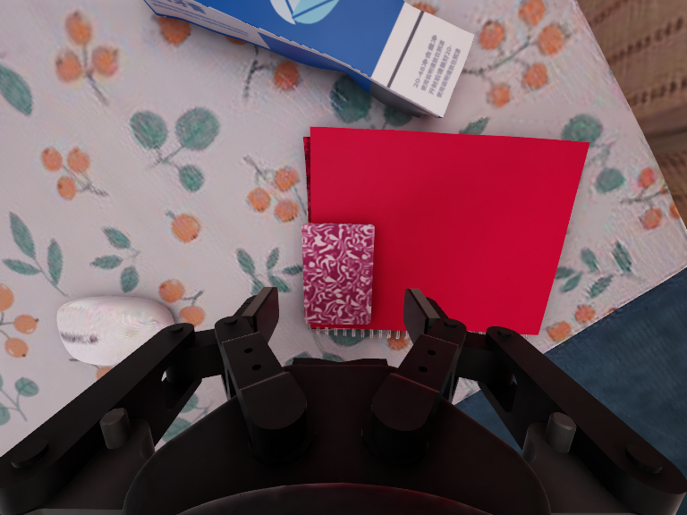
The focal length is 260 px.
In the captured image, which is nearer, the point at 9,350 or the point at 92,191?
the point at 92,191

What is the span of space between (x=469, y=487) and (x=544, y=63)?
0.284 metres

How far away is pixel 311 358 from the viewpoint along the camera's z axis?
88 mm

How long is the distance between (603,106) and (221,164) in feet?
1.040

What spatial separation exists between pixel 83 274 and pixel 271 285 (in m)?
0.171

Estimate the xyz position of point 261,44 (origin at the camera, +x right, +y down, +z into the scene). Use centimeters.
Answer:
(-6.1, -16.0, 19.8)

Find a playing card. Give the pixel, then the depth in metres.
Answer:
[333,291], 0.220 metres

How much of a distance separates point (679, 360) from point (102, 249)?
0.564 m

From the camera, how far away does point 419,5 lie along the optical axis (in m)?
0.200

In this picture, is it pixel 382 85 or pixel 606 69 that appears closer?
pixel 382 85

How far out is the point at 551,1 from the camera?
199 millimetres

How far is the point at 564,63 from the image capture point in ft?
0.680

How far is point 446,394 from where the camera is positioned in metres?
0.086

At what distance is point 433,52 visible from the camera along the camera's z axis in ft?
0.565

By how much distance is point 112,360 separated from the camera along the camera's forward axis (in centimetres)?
22.6

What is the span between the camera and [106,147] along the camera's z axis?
0.218 meters

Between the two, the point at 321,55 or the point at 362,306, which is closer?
the point at 321,55

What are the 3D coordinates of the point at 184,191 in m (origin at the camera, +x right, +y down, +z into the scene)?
(-0.136, -0.056, 0.227)
